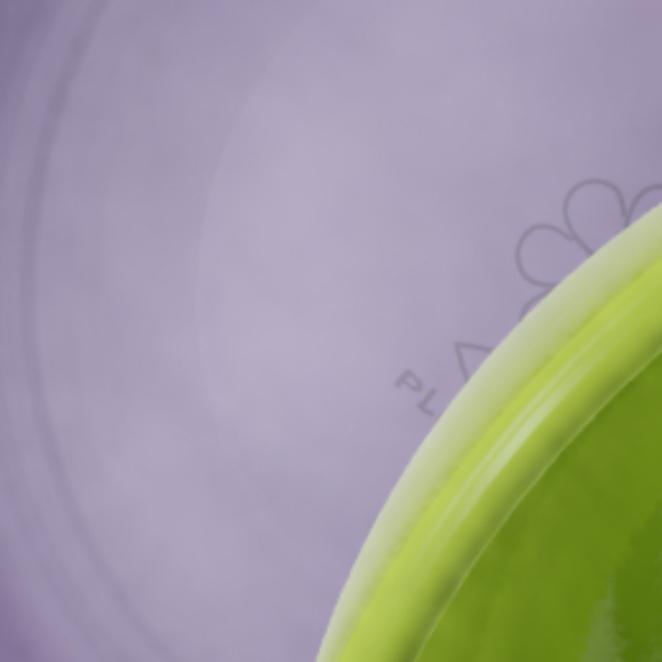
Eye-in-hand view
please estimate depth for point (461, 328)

About 8.2 in

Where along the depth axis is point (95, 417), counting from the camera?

About 7.9 in

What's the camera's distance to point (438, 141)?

About 8.0 in

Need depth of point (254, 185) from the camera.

About 7.9 in

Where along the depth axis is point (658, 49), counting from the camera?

About 8.1 in

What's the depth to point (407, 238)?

About 8.1 in

